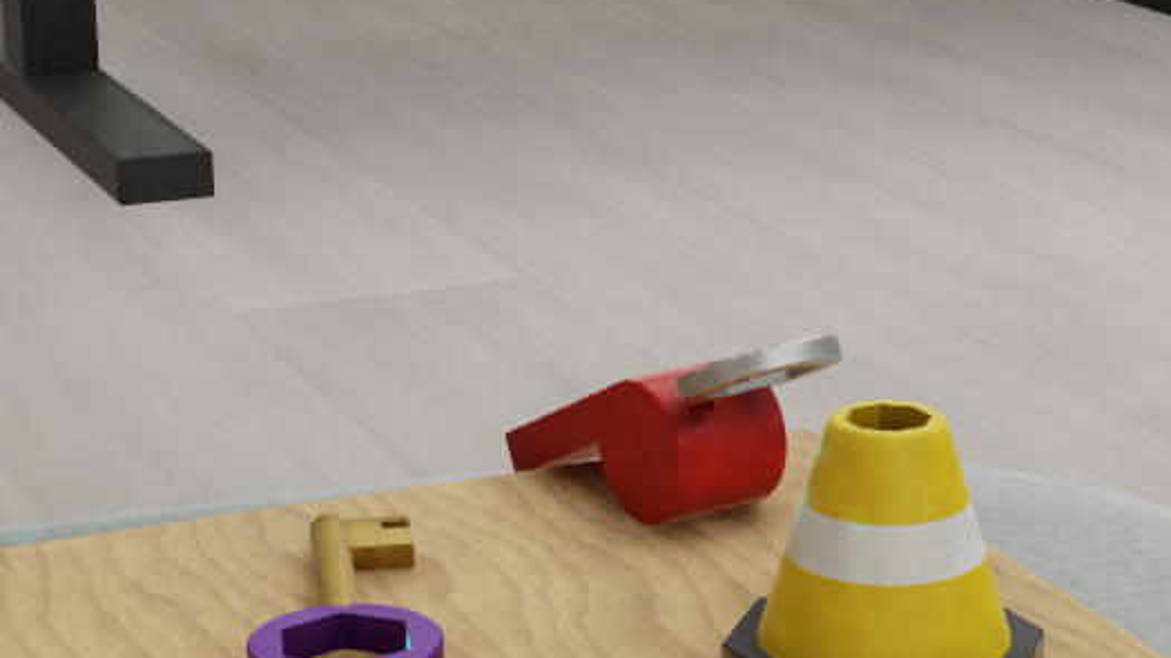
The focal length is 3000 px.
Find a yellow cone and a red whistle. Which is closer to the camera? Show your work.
Yellow cone: pixel (893, 523), depth ≈ 31.4 cm
Red whistle: pixel (710, 462), depth ≈ 37.9 cm
Compare the depths: 31.4 < 37.9
Closer to the camera: yellow cone
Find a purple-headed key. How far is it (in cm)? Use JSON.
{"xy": [284, 654], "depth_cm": 34.0}
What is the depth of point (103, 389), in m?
1.727
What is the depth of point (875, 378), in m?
1.760
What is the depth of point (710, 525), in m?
0.386
